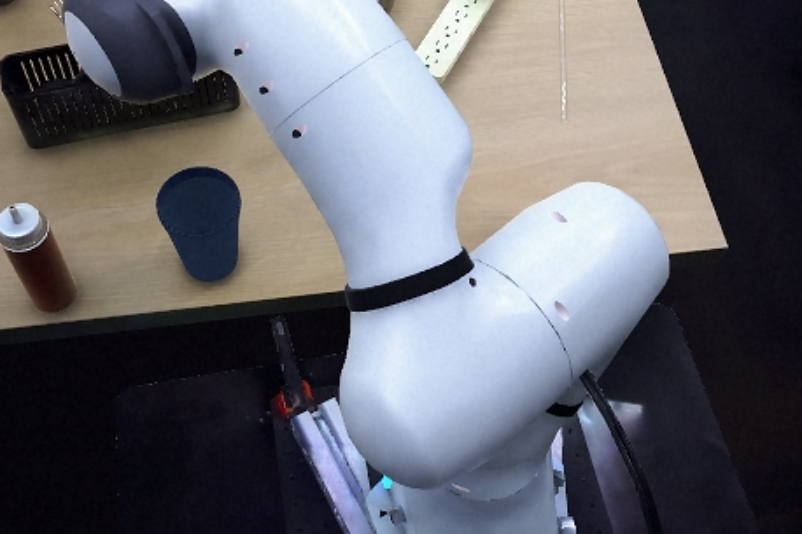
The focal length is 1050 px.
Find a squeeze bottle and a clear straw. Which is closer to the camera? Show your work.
Squeeze bottle: at (41, 268), depth ≈ 105.0 cm
Clear straw: at (561, 60), depth ≈ 134.4 cm
Compare the depths: 105.0 < 134.4
Closer: squeeze bottle
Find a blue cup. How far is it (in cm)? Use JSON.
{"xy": [207, 209], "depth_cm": 115.0}
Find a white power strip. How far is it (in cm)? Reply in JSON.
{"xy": [454, 14], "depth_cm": 135.8}
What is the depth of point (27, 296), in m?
1.139
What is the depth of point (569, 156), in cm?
127.2
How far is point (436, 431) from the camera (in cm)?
61.5
